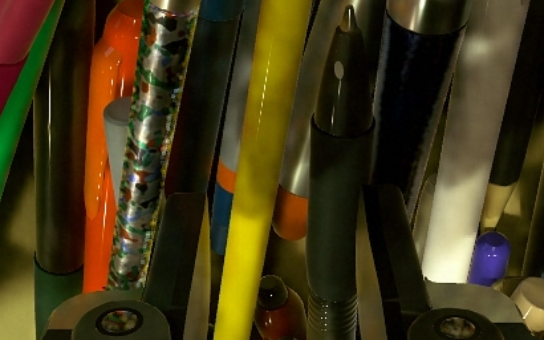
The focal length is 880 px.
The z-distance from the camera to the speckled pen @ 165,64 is 0.125 m.
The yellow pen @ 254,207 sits 0.161 m from the camera.
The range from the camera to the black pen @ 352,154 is 0.148 m.
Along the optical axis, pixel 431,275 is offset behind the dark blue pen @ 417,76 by 0.040 m.
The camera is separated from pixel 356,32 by 0.138 m.
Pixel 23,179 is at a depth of 0.180 m.
